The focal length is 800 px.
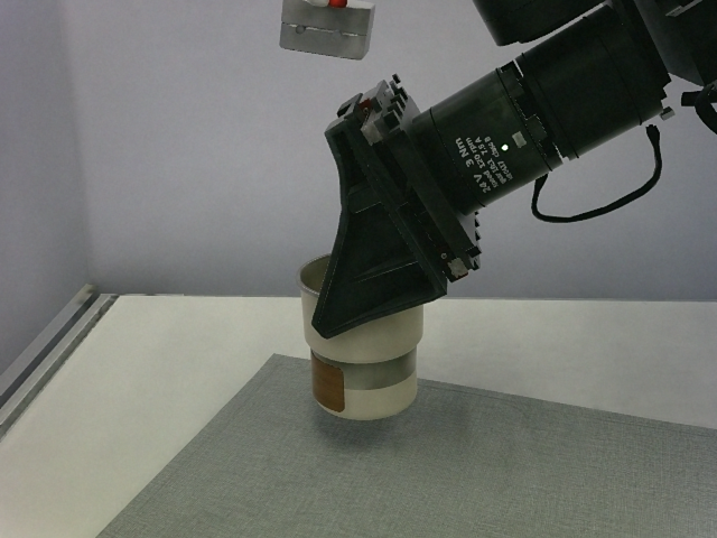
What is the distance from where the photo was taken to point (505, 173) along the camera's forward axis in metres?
0.374

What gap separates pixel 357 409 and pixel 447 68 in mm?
347

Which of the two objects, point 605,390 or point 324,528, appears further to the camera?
point 605,390

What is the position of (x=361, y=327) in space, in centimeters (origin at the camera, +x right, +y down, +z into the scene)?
(0.2, 3.3, 44.1)

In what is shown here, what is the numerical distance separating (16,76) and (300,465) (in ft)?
1.259

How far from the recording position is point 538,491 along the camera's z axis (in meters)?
0.459

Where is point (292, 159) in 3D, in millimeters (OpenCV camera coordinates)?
(-60, -100, 730)

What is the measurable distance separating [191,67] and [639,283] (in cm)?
45.7

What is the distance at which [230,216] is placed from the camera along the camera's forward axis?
0.757 m

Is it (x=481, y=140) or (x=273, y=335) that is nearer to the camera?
(x=481, y=140)

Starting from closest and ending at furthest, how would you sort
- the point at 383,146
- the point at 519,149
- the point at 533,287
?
1. the point at 519,149
2. the point at 383,146
3. the point at 533,287

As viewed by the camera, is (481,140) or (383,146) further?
(383,146)

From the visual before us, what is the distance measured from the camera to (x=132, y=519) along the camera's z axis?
44.0cm

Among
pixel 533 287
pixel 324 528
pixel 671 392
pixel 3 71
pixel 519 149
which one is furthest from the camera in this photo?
pixel 533 287

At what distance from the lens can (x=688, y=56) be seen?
340 mm

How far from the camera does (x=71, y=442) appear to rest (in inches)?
20.16

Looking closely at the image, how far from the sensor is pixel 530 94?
0.372 metres

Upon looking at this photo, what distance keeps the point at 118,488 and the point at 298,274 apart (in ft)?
0.540

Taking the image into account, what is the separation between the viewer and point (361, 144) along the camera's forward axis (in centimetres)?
37.0

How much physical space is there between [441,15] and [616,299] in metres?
0.303

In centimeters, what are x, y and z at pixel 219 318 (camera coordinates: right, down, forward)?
(-11.9, 4.2, 67.8)

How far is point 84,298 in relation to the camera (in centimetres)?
75.8

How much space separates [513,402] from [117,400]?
27.6 centimetres
